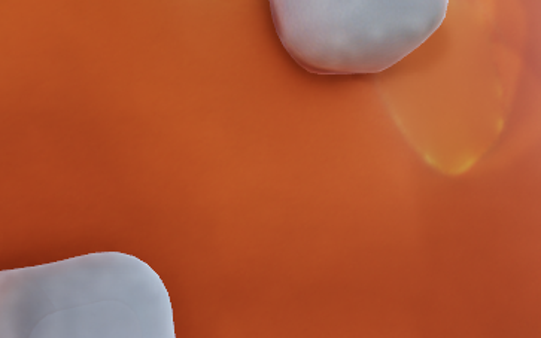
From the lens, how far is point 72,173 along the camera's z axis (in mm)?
297

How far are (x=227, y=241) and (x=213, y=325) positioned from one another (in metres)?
0.039

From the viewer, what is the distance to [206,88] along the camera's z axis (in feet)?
1.116

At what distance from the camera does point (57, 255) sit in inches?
11.27

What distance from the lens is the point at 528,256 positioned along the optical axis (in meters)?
0.434

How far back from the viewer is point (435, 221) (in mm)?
401

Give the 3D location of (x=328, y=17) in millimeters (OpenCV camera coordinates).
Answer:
(27, -73, 342)

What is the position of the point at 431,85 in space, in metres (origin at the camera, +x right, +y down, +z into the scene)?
(0.092, -0.048, 0.420)

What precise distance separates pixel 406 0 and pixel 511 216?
15.8 cm

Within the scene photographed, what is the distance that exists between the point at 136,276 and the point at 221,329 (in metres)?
0.081

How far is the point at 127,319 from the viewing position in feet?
0.802

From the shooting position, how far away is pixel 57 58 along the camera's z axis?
0.994 feet

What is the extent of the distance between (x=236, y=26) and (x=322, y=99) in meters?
0.060

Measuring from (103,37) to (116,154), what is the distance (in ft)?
0.179

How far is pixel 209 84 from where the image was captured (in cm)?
34.2

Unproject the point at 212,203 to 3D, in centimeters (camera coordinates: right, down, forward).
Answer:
(-2.8, 1.6, 33.0)

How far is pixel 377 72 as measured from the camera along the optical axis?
40.1 centimetres
